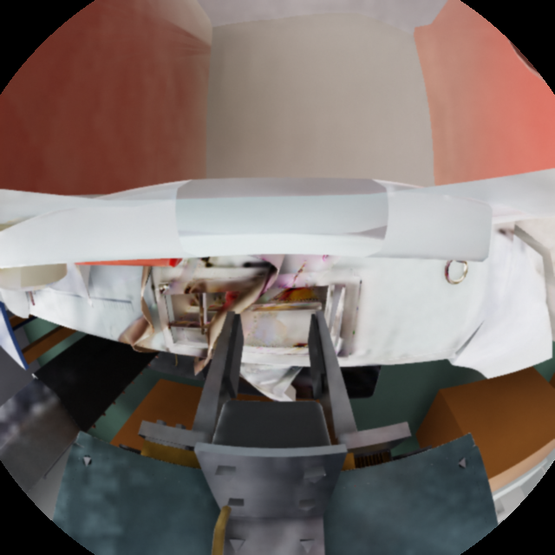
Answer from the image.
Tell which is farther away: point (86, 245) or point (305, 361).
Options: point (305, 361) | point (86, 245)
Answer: point (305, 361)
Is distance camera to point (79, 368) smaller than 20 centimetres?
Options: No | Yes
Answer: No
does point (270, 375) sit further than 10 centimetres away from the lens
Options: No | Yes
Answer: Yes
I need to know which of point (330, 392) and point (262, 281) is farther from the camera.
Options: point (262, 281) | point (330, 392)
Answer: point (262, 281)
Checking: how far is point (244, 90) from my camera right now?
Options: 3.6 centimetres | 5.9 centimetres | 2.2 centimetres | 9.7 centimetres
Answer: 9.7 centimetres
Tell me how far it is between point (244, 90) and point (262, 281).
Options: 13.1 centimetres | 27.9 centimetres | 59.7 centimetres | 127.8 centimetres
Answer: 13.1 centimetres
